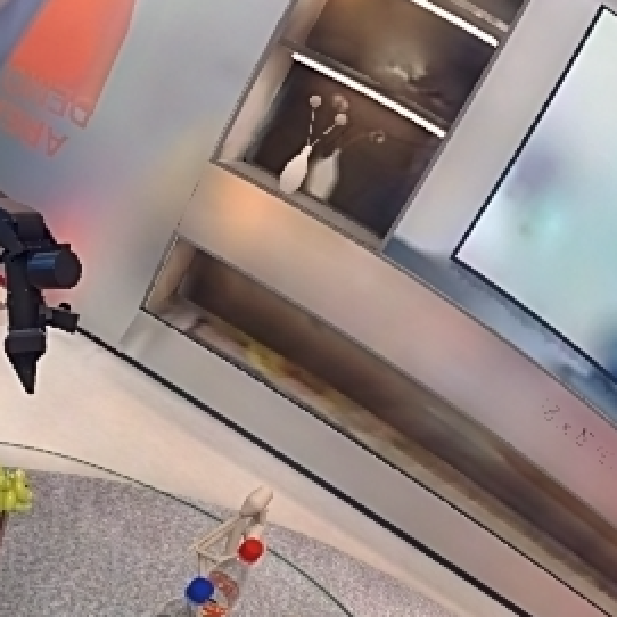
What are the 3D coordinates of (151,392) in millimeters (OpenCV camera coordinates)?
(-564, 297, 2001)

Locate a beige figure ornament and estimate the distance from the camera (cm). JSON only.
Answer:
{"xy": [262, 495], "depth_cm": 83.9}

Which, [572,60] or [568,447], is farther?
[568,447]

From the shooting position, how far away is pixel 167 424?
1.883 m

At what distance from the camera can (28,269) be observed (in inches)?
30.10

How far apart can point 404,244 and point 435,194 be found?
7.49 inches

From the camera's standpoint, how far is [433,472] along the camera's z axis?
6.807 feet

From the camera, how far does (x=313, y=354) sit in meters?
2.237

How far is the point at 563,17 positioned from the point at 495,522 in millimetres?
1753

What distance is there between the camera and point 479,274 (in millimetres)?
1765

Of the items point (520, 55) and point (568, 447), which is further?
point (568, 447)

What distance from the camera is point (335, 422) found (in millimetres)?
1994

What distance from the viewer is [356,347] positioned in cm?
219.5

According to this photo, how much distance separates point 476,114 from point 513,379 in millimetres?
835

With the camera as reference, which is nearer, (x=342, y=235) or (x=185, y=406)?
(x=342, y=235)

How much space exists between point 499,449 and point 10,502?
6.164 feet

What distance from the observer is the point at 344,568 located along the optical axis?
169.1cm

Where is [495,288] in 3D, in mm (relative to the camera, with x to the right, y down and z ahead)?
(585, -81, 1763)
